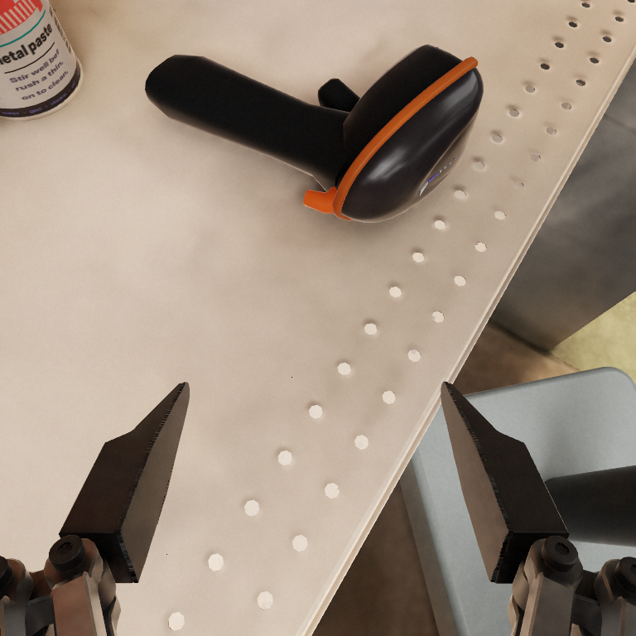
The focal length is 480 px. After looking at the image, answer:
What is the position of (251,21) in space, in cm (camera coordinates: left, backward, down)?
(4.6, -33.0, -20.6)

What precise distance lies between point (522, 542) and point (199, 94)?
0.836ft

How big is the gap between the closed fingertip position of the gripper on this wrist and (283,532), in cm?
8.6

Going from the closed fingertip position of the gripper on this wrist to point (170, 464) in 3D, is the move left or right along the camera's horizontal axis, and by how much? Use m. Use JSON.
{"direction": "left", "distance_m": 0.042}

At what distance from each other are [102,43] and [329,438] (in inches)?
11.69

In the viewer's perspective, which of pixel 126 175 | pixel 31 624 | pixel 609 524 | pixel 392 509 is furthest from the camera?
pixel 392 509

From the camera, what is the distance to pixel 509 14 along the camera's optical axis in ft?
1.122

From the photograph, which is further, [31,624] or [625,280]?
[625,280]

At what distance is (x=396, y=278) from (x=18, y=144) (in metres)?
0.236

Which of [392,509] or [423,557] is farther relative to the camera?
[392,509]

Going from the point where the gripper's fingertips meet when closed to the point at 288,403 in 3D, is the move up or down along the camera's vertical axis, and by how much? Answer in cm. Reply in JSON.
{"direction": "down", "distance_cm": 2.1}

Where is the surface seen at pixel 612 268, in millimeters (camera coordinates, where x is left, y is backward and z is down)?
(-655, -1061, -110)

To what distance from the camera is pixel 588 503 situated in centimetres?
84.5

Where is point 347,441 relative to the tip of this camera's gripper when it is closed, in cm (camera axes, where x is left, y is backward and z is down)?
(-1.5, -5.9, 3.7)

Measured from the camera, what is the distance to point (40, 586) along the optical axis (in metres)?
0.098

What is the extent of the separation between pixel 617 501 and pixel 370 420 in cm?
75.0

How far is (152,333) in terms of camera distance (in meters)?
0.240

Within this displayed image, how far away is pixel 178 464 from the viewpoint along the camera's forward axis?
8.51 inches

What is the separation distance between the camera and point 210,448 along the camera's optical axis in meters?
0.219

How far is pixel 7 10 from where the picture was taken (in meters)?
0.239

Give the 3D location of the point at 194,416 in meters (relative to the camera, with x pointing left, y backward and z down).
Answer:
(0.058, -0.225, 0.047)

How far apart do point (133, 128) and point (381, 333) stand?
0.195 meters

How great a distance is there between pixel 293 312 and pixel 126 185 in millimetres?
125

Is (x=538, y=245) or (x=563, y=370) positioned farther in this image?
(x=563, y=370)

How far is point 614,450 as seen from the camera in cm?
108.6

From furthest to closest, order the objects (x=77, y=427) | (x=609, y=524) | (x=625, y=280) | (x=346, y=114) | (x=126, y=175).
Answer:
(x=625, y=280) → (x=609, y=524) → (x=126, y=175) → (x=346, y=114) → (x=77, y=427)

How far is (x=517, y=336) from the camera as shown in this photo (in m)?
1.463
